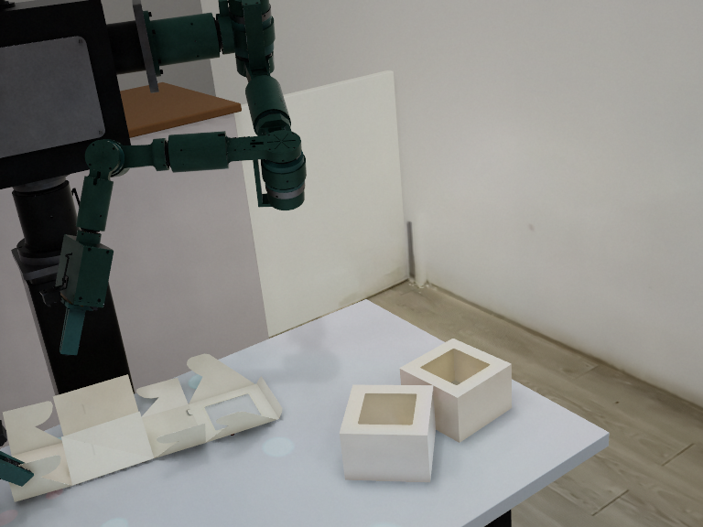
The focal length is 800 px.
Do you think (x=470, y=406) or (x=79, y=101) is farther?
(x=79, y=101)

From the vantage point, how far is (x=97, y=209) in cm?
120.6

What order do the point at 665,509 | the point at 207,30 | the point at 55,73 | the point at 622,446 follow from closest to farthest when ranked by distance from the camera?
the point at 55,73, the point at 207,30, the point at 665,509, the point at 622,446

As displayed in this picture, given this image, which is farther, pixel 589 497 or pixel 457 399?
pixel 589 497

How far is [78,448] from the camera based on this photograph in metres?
1.193

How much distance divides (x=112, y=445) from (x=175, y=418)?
0.405 ft

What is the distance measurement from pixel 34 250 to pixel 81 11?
437 millimetres

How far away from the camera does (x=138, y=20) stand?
137.0 centimetres

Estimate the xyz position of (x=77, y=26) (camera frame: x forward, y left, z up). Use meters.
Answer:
(1.332, 0.459, 0.397)

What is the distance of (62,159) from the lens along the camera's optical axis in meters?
1.389

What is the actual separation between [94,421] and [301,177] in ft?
1.696

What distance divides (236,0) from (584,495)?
1.628 metres

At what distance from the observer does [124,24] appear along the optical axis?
1.424 meters

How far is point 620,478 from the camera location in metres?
2.281

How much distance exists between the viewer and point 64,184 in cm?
147.8

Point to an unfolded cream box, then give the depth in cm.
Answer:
[236,403], 132.6 cm

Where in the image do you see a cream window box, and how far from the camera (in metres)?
(482,382), 1.178 metres

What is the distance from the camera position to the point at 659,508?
2.161 m

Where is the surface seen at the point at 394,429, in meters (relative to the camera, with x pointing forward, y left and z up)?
(1.090, -0.060, -0.227)
